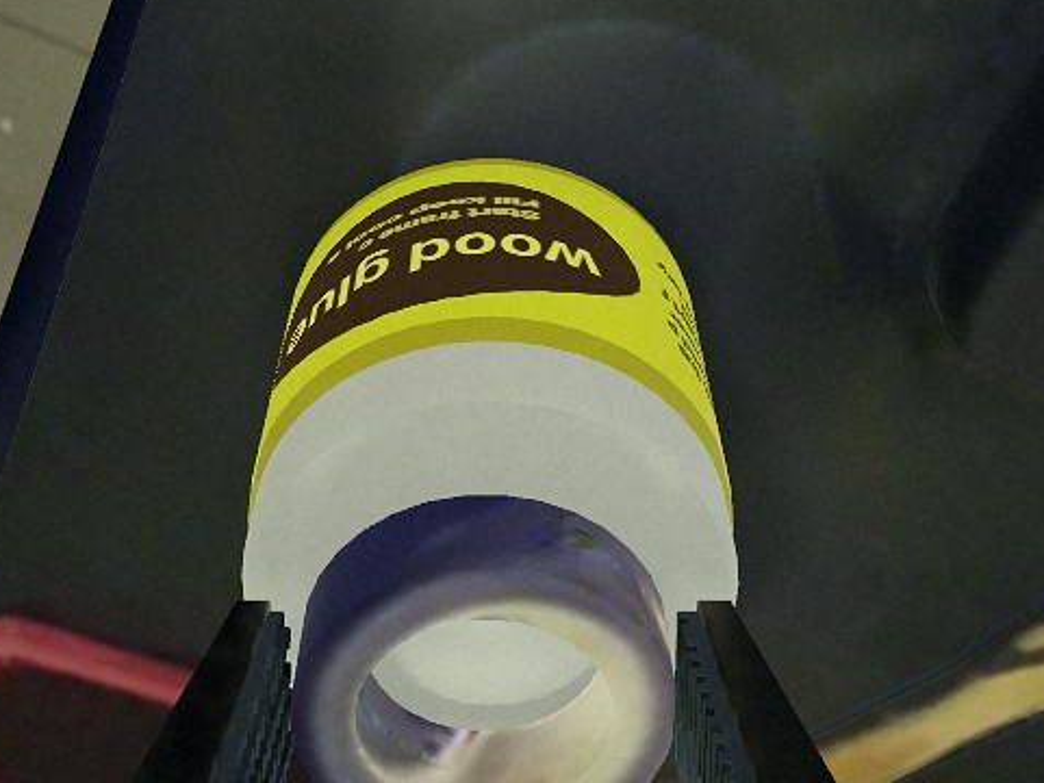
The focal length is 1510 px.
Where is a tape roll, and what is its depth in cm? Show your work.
Pixel: (576, 597)
Edge pixels: (300, 638), (668, 638)
Apparent size = 668 − 300 = 368 px
True size ≈ 5.0 cm
Distance = focal length × true size / apparent size = 1510 × 5.0 / 368 = 20.5 cm
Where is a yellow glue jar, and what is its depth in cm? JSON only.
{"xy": [413, 276], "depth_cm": 23.8}
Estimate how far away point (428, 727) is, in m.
0.231
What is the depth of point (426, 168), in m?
0.272
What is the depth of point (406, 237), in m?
0.251
